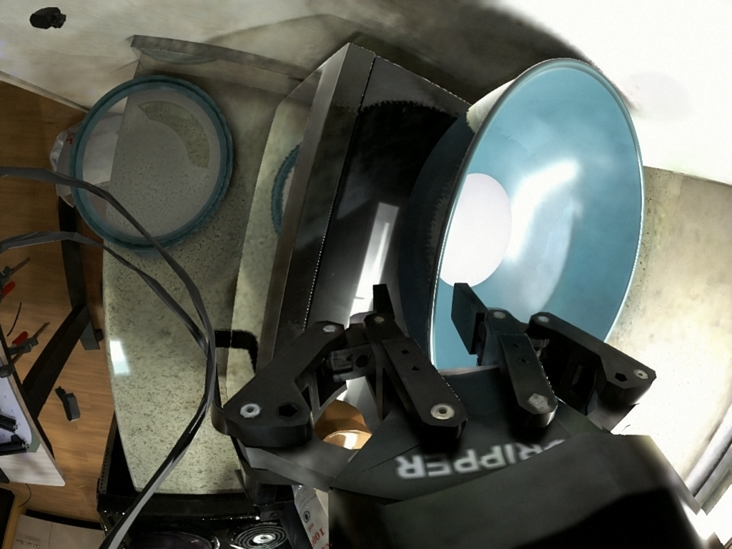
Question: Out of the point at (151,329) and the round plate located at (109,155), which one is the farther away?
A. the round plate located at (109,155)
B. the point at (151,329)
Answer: B

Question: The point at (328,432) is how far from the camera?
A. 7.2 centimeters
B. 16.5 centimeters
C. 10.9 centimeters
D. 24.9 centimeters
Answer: D

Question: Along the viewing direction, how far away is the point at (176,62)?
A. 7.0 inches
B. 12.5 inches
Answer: B

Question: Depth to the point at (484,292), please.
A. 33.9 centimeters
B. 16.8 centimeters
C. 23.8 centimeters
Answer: A

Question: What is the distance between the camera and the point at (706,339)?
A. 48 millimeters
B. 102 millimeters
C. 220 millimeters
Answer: C

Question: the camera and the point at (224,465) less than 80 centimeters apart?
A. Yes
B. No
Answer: A

